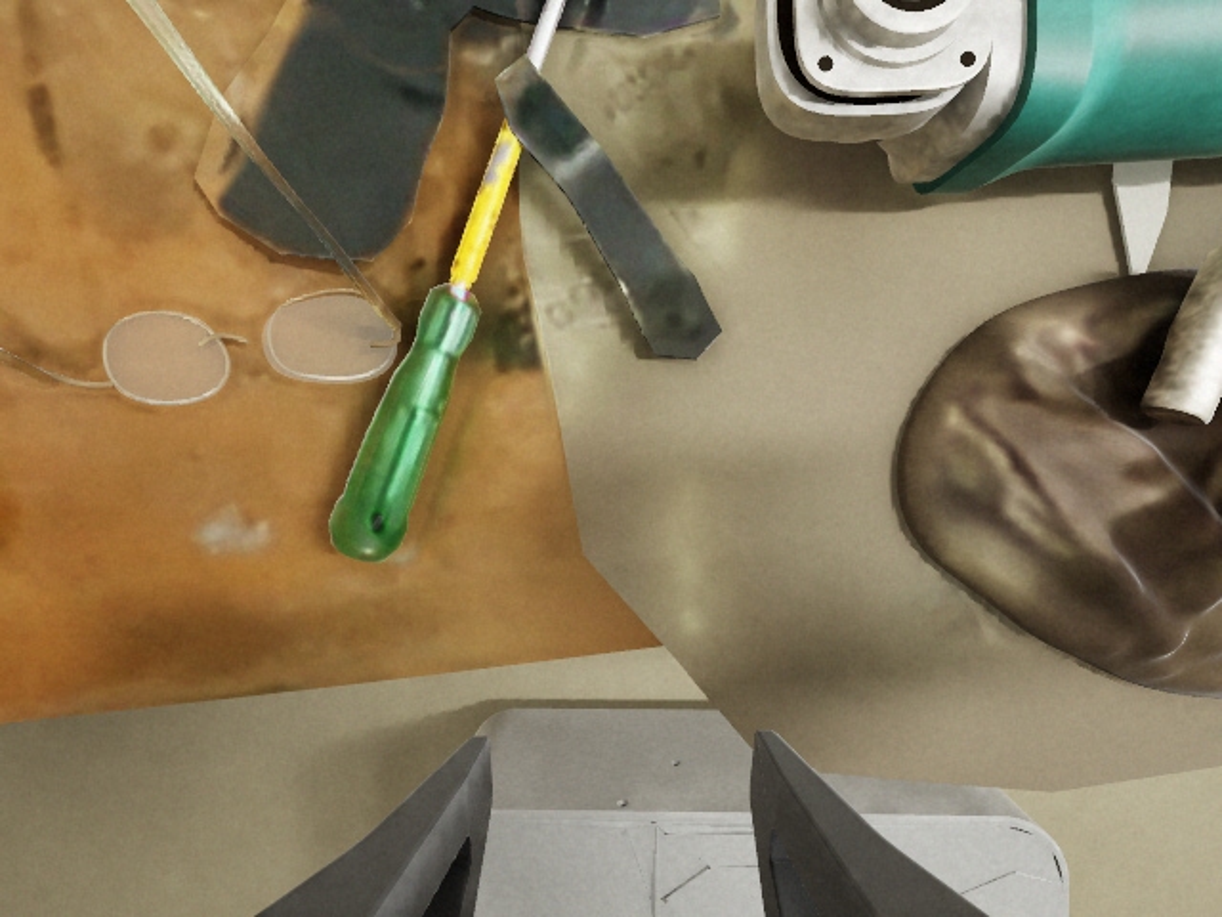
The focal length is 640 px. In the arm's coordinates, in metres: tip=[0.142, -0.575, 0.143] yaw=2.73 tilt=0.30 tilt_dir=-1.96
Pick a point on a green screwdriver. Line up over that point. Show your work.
Green screwdriver: at (396, 432)
Going straight down, the gripper lands at: (626, 570)
Error right in the image ≈ -0.088 m
Error up in the image ≈ 0.056 m
Image right, in the arm's axes = (cos(yaw), sin(yaw)) = (cos(2.73), sin(2.73)) = (-0.916, 0.400)
Image up, in the arm's axes = (-sin(yaw), cos(yaw)) = (-0.400, -0.916)
Move = error right · image right + error up · image up = -0.088 · (-0.916, 0.400) + 0.056 · (-0.400, -0.916) = (0.058, -0.086) m
New position = tip + move = (0.142, -0.575) + (0.058, -0.086) = (0.200, -0.661) m
Length of the move = √(0.058² + (-0.086)²) = 0.104 m
Lined up before the move (within 0.02 m)? 0.104 ≥ 0.02, so no
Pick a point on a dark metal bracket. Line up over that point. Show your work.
Dark metal bracket: at (533, 119)
Going straight down, the gripper lands at: (626, 570)
Error right in the image ≈ -0.038 m
Error up in the image ≈ 0.173 m
Image right, in the arm's axes = (cos(yaw), sin(yaw)) = (cos(2.73), sin(2.73)) = (-0.916, 0.400)
Image up, in the arm's axes = (-sin(yaw), cos(yaw)) = (-0.400, -0.916)
Move = error right · image right + error up · image up = -0.038 · (-0.916, 0.400) + 0.173 · (-0.400, -0.916) = (-0.034, -0.174) m
New position = tip + move = (0.142, -0.575) + (-0.034, -0.174) = (0.108, -0.749) m
Length of the move = √((-0.034)² + (-0.174)²) = 0.177 m
Lined up before the move (within 0.02 m)? 0.177 ≥ 0.02, so no
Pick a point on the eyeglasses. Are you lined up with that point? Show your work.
Eyeglasses: at (302, 335)
Going straight down, the gripper lands at: (626, 570)
Error right in the image ≈ -0.136 m
Error up in the image ≈ 0.094 m
Image right, in the arm's axes = (cos(yaw), sin(yaw)) = (cos(2.73), sin(2.73)) = (-0.916, 0.400)
Image up, in the arm's axes = (-sin(yaw), cos(yaw)) = (-0.400, -0.916)
Move = error right · image right + error up · image up = -0.136 · (-0.916, 0.400) + 0.094 · (-0.400, -0.916) = (0.087, -0.141) m
New position = tip + move = (0.142, -0.575) + (0.087, -0.141) = (0.229, -0.716) m
Length of the move = √(0.087² + (-0.141)²) = 0.166 m
Lined up (within 0.02 m)? 0.166 ≥ 0.02, so no
